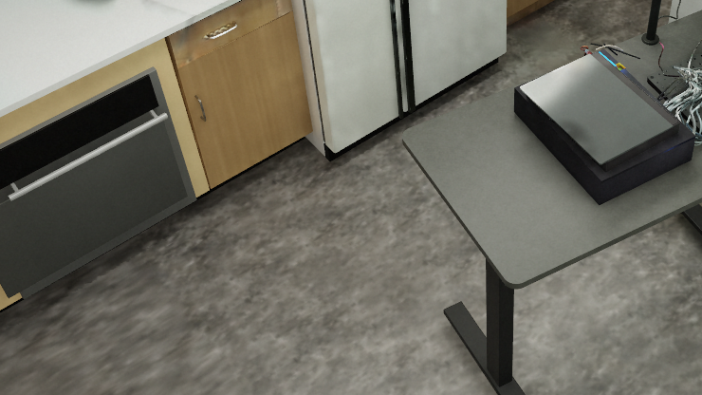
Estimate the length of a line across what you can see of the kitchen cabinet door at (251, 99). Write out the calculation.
True size ≈ 44.9 cm
Edges: (192, 128), (303, 74)
Size in the image = sqrt((303 - 192)^2 + (128 - 74)^2) = 123 px
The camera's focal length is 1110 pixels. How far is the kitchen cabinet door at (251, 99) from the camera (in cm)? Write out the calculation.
Distance = focal length * true size / size in the image = 1110 * 44.9 / 123 = 405.2 cm
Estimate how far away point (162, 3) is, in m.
3.572
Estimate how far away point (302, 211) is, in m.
4.108
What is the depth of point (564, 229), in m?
2.775
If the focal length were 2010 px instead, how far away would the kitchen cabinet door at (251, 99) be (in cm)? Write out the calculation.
Distance = focal length * true size / size in the image = 2010 * 44.9 / 123 = 733.7 cm
